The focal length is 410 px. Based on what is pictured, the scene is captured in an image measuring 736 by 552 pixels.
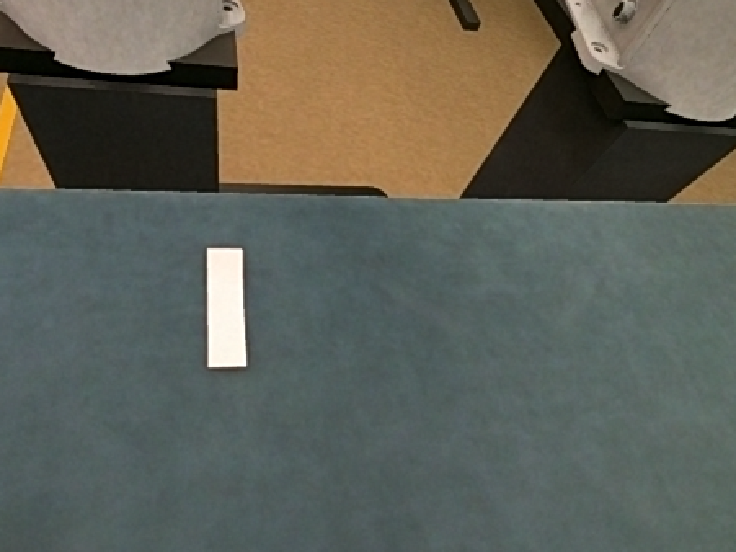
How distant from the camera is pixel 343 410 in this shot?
0.662 ft

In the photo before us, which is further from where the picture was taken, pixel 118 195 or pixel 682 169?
pixel 682 169

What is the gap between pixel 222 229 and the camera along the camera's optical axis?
24.5 centimetres

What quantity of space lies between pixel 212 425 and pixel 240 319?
2.32 inches

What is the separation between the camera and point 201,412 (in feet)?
0.584

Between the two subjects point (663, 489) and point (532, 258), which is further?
point (532, 258)

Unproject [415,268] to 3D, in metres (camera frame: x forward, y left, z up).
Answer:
(0.272, -0.025, 0.000)

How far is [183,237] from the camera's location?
0.233m

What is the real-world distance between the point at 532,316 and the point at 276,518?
196 mm

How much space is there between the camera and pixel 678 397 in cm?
27.4

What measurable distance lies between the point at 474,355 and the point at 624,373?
0.313 ft

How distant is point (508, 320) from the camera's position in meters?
0.270

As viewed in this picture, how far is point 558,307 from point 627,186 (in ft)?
0.965

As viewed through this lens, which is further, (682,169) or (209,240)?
(682,169)

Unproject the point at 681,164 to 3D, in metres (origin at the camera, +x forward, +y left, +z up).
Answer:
(0.509, -0.301, 0.099)

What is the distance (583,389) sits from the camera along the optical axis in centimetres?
25.6

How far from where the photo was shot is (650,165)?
49.9cm

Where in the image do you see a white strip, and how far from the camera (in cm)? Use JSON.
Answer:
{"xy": [232, 281], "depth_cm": 22.2}
